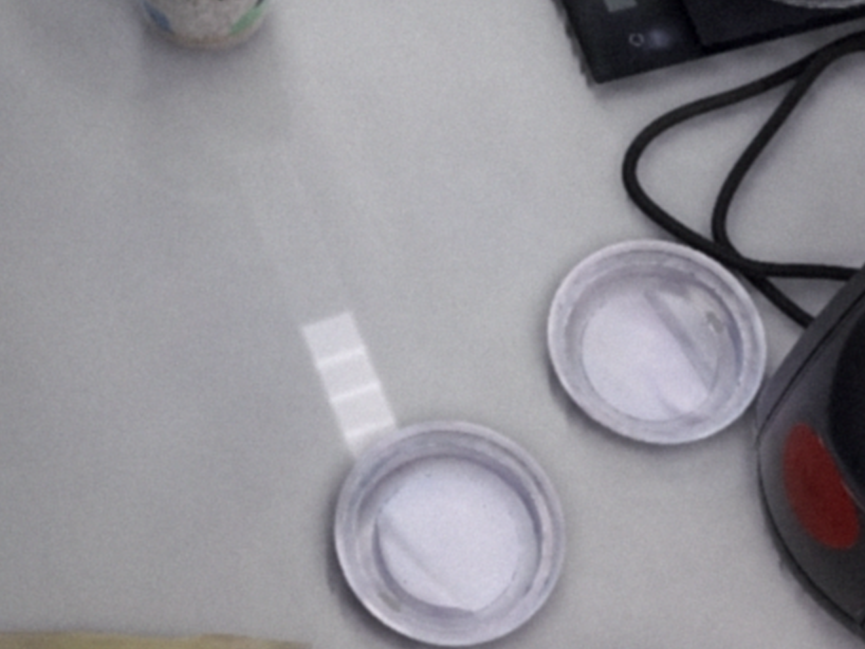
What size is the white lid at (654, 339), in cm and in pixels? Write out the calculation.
True size ≈ 9.2 cm
Opposite edges: (578, 264), (734, 419)
Size in the image = √((734 - 578)² + (419 - 264)²) = 220 px
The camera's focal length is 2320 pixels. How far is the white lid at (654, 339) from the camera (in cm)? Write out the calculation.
Distance = focal length × true size / size in the image = 2320 × 9.2 / 220 = 97.0 cm
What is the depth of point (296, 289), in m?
1.009
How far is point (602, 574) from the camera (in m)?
0.949
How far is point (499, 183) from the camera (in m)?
1.043
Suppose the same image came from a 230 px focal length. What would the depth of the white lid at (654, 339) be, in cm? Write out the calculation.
Distance = focal length × true size / size in the image = 230 × 9.2 / 220 = 9.6 cm
